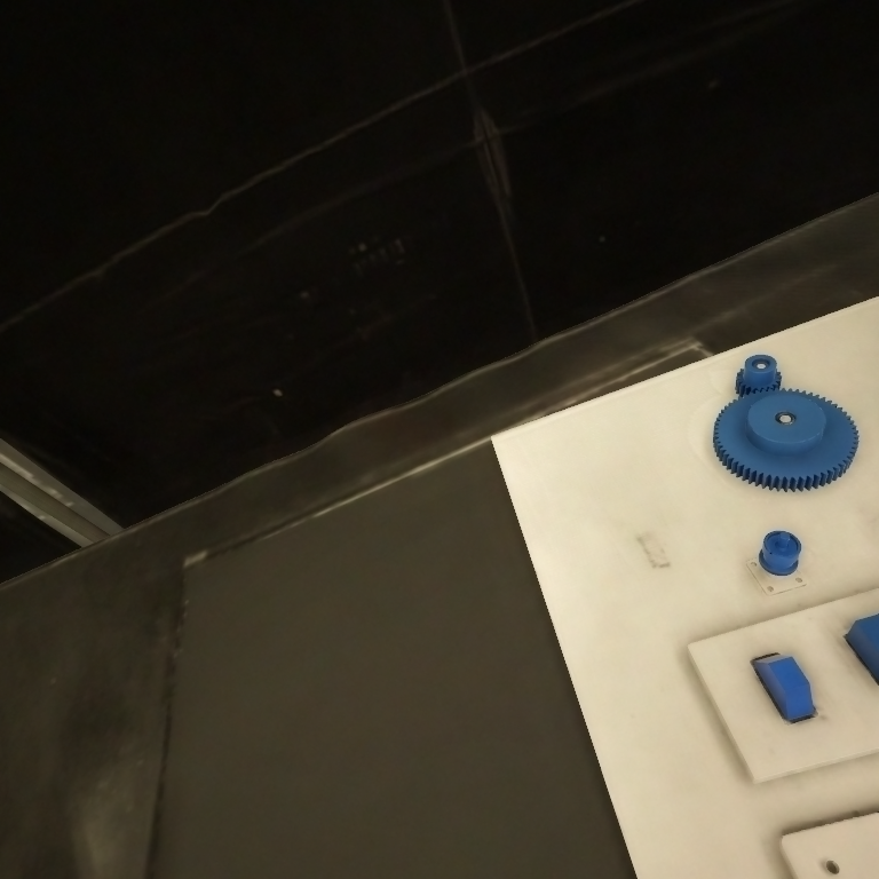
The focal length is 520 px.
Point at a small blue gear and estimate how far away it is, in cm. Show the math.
Position in the image: (769, 380)
Edges: (753, 355), (760, 392)
Size in pixels = √((760 − 753)² + (392 − 355)²) = 38 px
Real size ≈ 2.1 cm
Depth = focal length × real size / size in pixels = 520 × 2.1 / 38 = 28.7 cm
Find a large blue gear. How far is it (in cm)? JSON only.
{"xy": [802, 445], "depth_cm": 24.9}
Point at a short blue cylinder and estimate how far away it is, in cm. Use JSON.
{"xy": [782, 554], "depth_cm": 21.3}
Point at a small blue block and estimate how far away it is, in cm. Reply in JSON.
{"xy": [783, 686], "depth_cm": 18.4}
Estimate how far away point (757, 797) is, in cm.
18.6
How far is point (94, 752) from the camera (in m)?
0.295
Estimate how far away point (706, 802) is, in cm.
19.0
